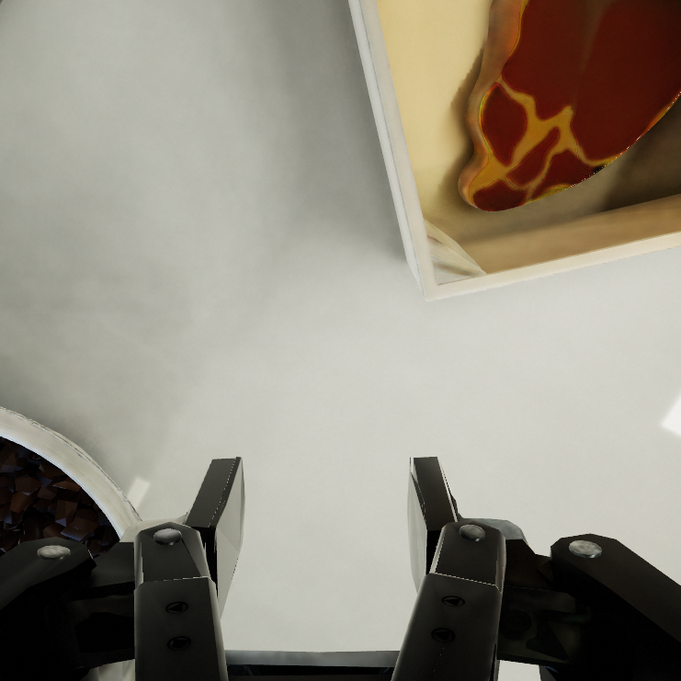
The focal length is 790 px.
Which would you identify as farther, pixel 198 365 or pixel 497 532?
pixel 198 365

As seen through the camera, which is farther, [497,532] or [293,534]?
[293,534]

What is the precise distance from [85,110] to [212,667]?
0.23 metres

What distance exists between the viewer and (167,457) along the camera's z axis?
313mm

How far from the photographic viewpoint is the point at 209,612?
111mm

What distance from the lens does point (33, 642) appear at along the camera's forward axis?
136mm

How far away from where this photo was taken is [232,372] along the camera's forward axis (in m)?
0.30

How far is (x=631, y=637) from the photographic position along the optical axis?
0.430 feet

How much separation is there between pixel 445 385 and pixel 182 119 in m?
0.14

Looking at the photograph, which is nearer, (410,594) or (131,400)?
(131,400)

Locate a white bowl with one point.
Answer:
(21, 429)

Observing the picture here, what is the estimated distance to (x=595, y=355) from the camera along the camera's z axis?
11.78 inches

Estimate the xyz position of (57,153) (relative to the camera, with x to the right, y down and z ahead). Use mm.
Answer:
(-101, -66, 282)

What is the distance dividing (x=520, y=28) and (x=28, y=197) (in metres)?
0.18

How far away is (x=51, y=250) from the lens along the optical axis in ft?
0.96

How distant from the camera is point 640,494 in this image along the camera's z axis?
0.31 meters

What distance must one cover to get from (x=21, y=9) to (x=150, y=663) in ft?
0.80

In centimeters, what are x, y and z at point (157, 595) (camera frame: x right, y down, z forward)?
(-2.7, 3.7, 11.5)
